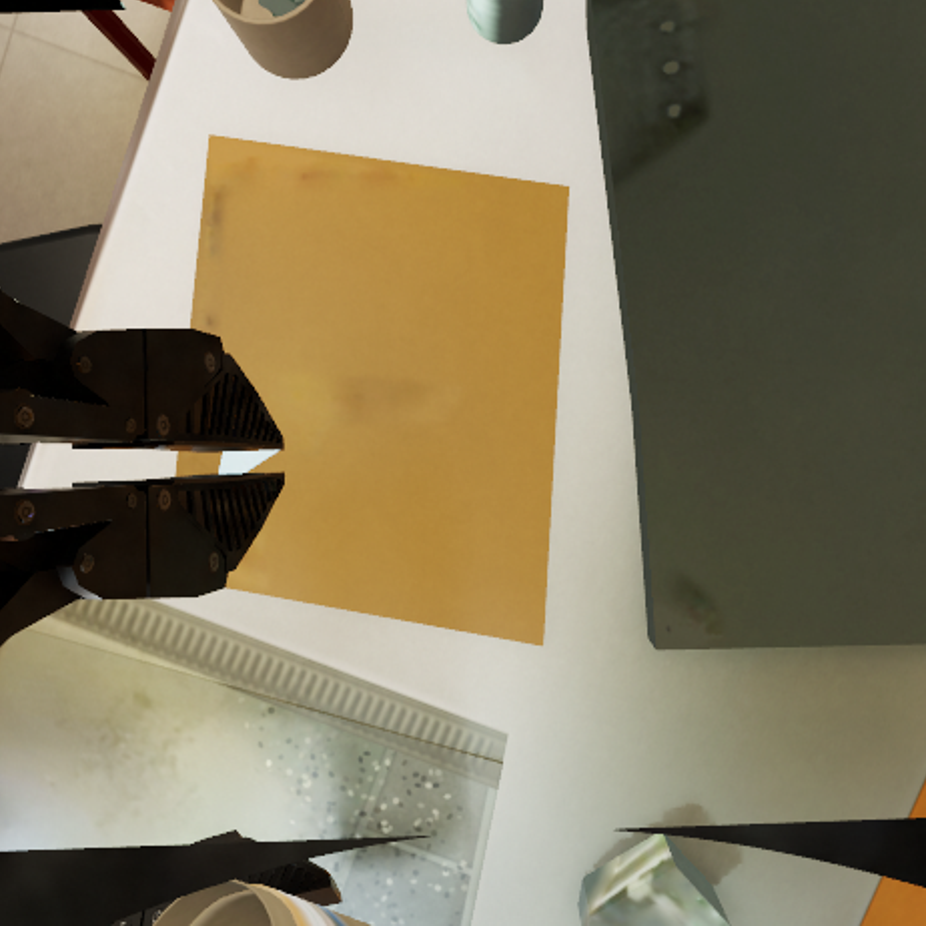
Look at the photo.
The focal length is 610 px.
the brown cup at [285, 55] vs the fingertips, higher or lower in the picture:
higher
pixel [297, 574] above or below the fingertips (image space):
below
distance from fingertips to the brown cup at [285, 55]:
20.6 centimeters
